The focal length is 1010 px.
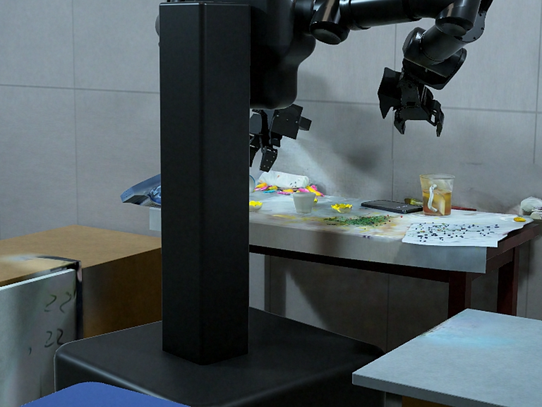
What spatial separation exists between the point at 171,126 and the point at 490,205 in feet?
2.94

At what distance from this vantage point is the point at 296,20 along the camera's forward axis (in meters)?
2.21

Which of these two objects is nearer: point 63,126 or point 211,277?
point 211,277

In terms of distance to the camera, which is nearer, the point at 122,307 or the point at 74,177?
the point at 122,307

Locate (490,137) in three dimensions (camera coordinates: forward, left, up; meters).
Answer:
(2.599, -0.567, 0.170)

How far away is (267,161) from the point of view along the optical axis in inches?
103.77

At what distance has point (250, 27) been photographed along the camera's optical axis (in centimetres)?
223.9

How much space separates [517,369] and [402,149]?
3.333ft

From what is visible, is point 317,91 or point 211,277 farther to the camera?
point 317,91

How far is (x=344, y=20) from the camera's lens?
6.975 ft

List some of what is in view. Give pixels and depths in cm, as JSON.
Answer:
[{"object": "black phone", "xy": [401, 210], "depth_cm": 260.1}, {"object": "white elongated block", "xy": [279, 179], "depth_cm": 292.3}, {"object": "white sheet", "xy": [413, 234], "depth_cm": 230.3}]

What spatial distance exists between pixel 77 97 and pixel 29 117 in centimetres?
24.3

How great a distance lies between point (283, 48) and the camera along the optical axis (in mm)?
2217

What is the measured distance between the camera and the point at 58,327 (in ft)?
8.89

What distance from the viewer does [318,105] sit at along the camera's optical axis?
287.2 cm

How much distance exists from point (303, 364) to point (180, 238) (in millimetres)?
399

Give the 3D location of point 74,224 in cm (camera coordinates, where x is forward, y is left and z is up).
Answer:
(347.8, 67.9, -7.2)

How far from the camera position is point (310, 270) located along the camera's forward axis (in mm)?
2962
